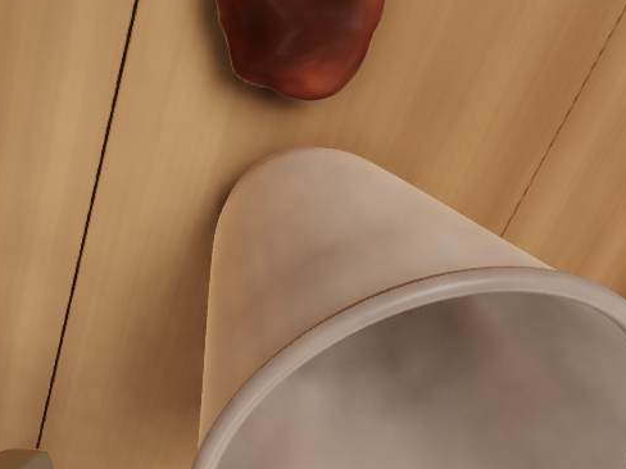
Does the camera see the whitish cup at pixel (408, 367) at a greater distance than the point at (399, 297)?
yes
Depth reading at the point at (57, 410) (mm)? Digits only.
252
Give me the depth of the point at (475, 300). Give it in mm. Digits only.
198
What's the camera's distance to the point at (438, 449) (mm)? Digits only.
193
For the log: distance between the point at (475, 300) and the whitish cup at pixel (408, 367) (mm)? Digits only.
34
Given 120 millimeters, is the point at (108, 459) nearer the camera than that?
no
